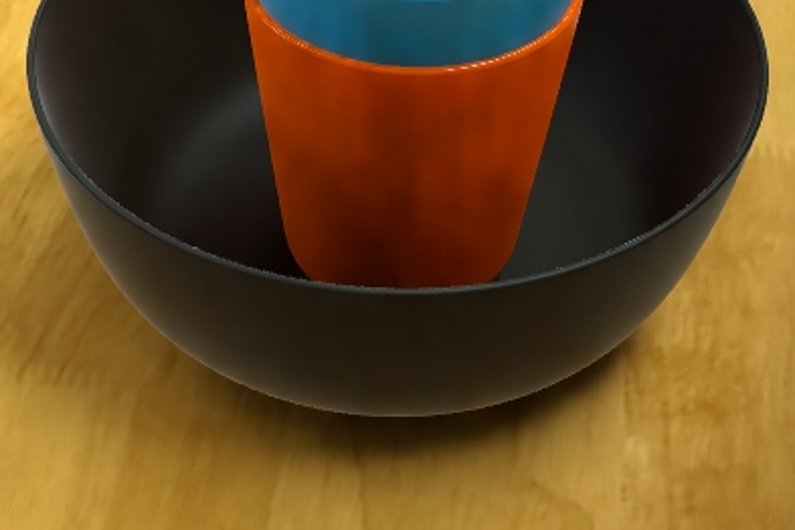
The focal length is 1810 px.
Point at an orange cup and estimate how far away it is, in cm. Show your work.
Position in the image: (340, 134)
Edge pixels: (265, 117), (547, 131)
Size in pixels = sqrt((547 - 265)**2 + (131 - 117)**2) = 282 px
Physical size ~ 6.4 cm
Distance from the camera = focal length * physical size / size in pixels = 1810 * 6.4 / 282 = 41.1 cm
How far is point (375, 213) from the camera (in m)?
0.409
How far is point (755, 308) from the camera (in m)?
0.445
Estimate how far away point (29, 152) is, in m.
0.494
